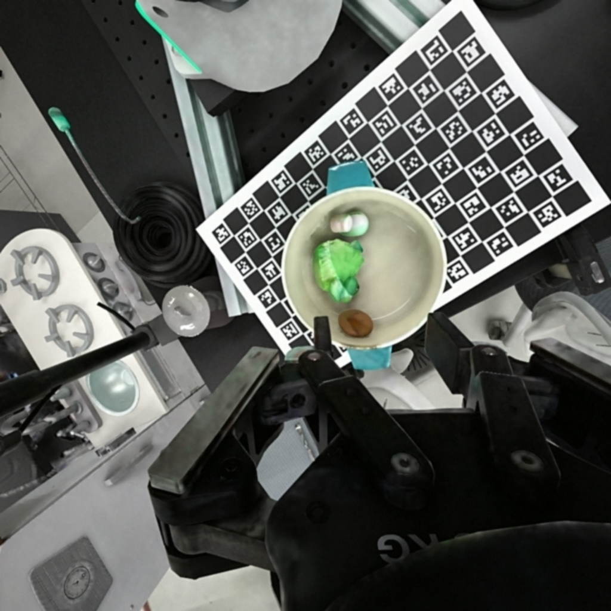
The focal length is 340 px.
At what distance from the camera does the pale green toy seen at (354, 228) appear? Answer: 0.299 m.
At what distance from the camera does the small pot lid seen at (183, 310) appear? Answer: 0.357 m.
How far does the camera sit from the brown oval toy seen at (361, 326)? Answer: 0.291 m.
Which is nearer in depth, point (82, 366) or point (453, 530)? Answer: Point (453, 530).
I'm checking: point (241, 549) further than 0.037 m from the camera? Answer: Yes.
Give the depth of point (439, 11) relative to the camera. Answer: 0.274 m.
